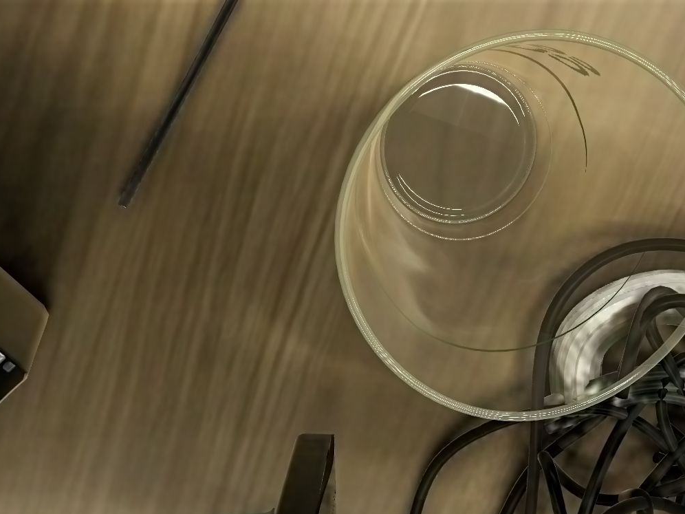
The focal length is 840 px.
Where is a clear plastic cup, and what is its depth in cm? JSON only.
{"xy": [522, 159], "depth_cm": 30.1}
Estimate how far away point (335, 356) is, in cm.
32.3
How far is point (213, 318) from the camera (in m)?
0.311
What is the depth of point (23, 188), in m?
0.285
